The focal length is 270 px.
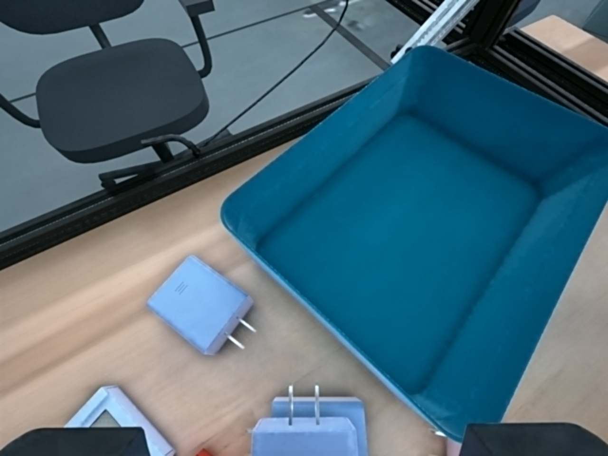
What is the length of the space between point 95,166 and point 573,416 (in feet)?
5.588

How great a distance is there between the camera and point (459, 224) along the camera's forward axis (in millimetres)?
241

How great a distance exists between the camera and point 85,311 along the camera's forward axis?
20.7 cm

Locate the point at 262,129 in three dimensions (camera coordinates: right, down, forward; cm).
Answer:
(-4.2, -9.9, 27.1)

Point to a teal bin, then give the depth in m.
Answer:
[490, 173], 0.267 m

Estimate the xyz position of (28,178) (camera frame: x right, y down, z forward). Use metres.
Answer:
(-1.306, -0.233, 1.277)

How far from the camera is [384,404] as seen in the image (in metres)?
0.183

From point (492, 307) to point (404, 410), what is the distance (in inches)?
3.63

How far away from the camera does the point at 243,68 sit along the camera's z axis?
1644mm

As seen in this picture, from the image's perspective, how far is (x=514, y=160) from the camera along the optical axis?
0.260 meters

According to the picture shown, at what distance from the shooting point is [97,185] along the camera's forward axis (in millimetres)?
1264

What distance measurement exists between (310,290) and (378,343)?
6.2cm

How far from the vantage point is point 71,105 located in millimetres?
814

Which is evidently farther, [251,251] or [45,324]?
[45,324]

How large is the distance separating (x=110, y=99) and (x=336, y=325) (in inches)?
39.10

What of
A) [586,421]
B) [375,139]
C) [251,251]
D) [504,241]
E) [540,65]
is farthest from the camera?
[540,65]

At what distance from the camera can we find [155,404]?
7.12 inches

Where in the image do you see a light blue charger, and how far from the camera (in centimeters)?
(194, 301), 18.2 centimeters

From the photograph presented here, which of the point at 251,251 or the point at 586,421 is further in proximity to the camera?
the point at 586,421
